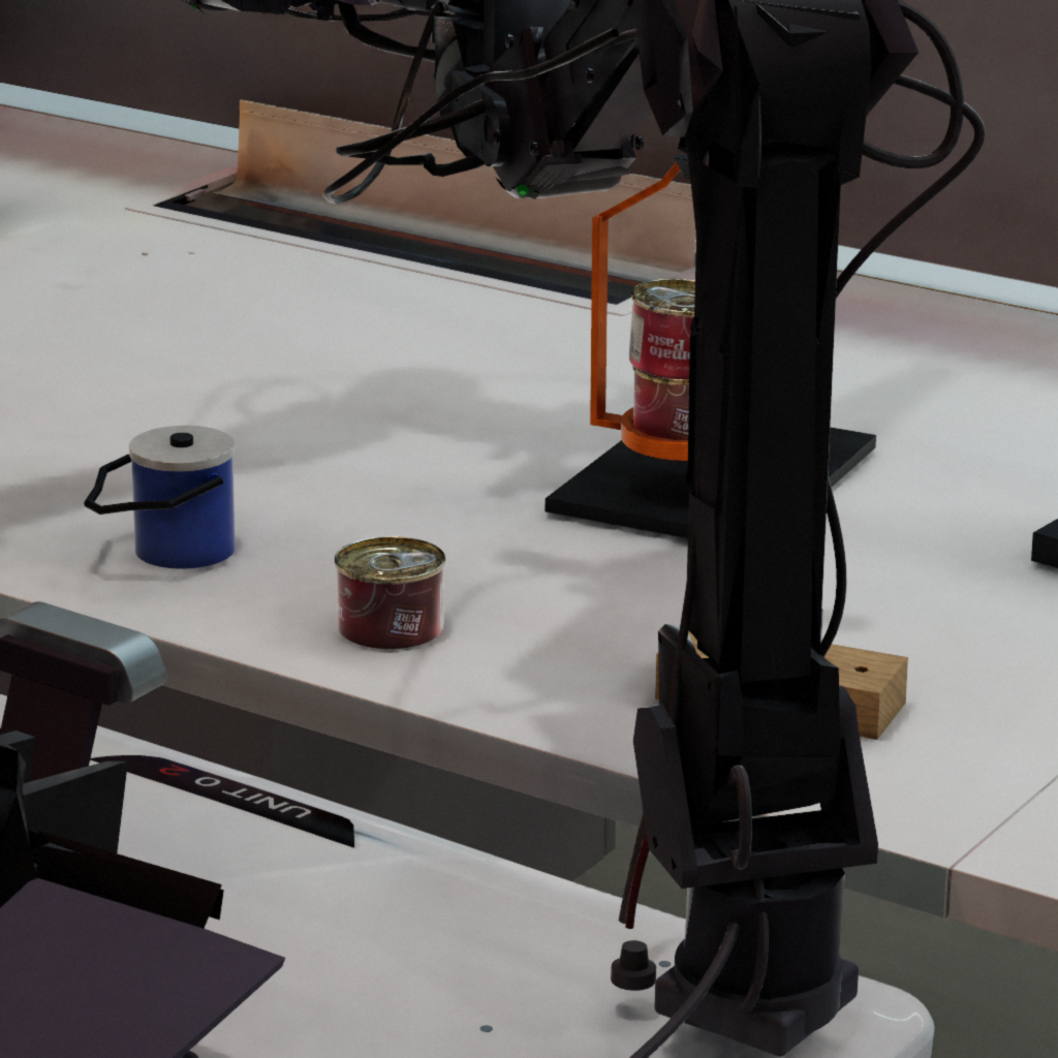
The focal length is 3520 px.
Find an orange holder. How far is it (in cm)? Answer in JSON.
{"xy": [655, 448], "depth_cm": 185.1}
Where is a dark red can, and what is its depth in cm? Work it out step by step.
Pixel: (403, 602)
Edge pixels: (336, 592), (443, 592)
Size in the image = 443 − 336 = 107 px
Actual size ≈ 5.2 cm
Distance from the camera = focal length × actual size / size in the image = 3520 × 5.2 / 107 = 171.1 cm
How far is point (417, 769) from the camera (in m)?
2.73
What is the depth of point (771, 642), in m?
1.32
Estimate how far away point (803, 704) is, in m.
1.34
